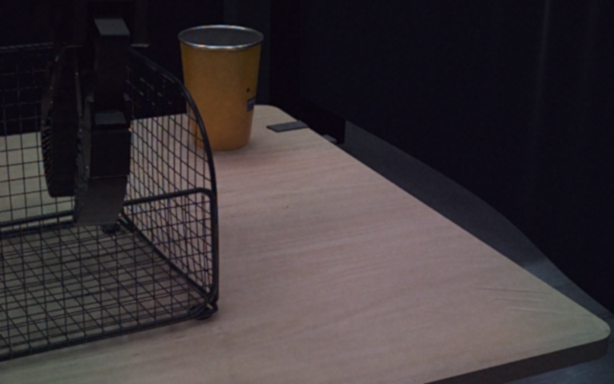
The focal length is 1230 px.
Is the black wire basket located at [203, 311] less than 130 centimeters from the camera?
yes
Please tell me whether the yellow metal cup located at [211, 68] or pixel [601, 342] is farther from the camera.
the yellow metal cup located at [211, 68]
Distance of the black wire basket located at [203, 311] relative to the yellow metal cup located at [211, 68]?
36.8 centimeters
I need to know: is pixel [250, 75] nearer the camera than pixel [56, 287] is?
no
